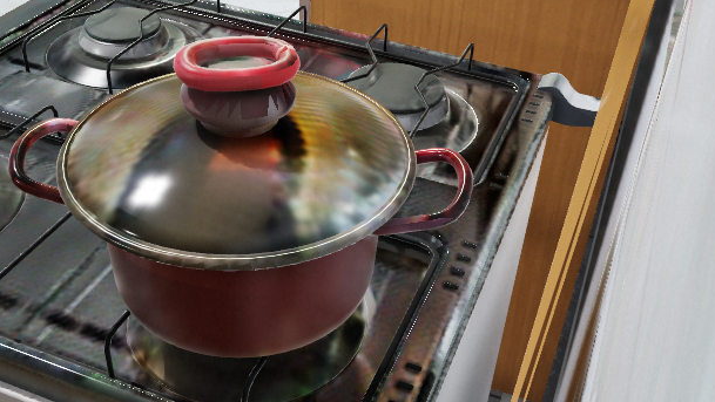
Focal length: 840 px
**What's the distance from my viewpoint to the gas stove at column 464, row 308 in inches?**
19.9 in

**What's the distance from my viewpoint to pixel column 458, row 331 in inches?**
19.5 in

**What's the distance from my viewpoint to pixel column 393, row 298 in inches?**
20.6 in

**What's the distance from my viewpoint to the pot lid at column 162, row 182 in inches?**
14.7 in

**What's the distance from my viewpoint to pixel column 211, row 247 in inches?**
13.9 in

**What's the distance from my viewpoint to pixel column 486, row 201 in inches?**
23.2 in

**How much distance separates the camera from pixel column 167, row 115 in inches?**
16.1 in

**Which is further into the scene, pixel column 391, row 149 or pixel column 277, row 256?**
pixel column 391, row 149

